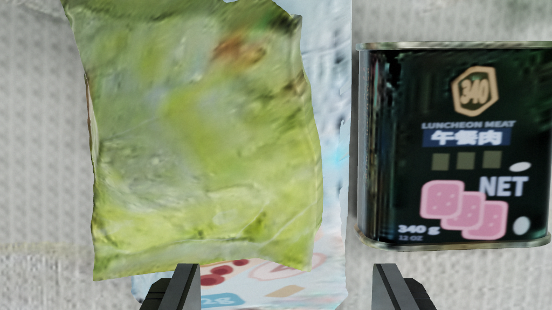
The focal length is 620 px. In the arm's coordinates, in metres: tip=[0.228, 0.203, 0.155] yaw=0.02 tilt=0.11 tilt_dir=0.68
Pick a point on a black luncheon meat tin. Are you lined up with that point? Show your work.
Black luncheon meat tin: at (440, 128)
Where the gripper would land: (272, 242)
Offset right in the image ≈ 0.074 m
Offset up in the image ≈ 0.046 m
Image right, in the arm's axes = (cos(yaw), sin(yaw)) = (cos(0.02), sin(0.02)) = (1.000, 0.020)
Image up, in the arm's axes = (-sin(yaw), cos(yaw)) = (-0.020, 1.000)
Move = offset right · image right + offset up · image up = 0.074 · (1.000, 0.020) + 0.046 · (-0.020, 1.000) = (0.073, 0.047) m
New position = tip + move = (0.228, 0.203) + (0.073, 0.047) = (0.301, 0.250) m
Distance to move = √(0.073² + 0.047²) = 0.087 m
Lined up (within 0.02 m)? 0.087 ≥ 0.02, so no
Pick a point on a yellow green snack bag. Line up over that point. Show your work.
Yellow green snack bag: at (184, 112)
Where the gripper would land: (272, 242)
Offset right in the image ≈ -0.034 m
Offset up in the image ≈ 0.057 m
Image right, in the arm's axes = (cos(yaw), sin(yaw)) = (cos(0.02), sin(0.02)) = (1.000, 0.020)
Image up, in the arm's axes = (-sin(yaw), cos(yaw)) = (-0.020, 1.000)
Move = offset right · image right + offset up · image up = -0.034 · (1.000, 0.020) + 0.057 · (-0.020, 1.000) = (-0.035, 0.056) m
New position = tip + move = (0.228, 0.203) + (-0.035, 0.056) = (0.193, 0.259) m
Distance to move = √((-0.035)² + 0.056²) = 0.066 m
Lined up already (within 0.02 m)? 0.066 ≥ 0.02, so no
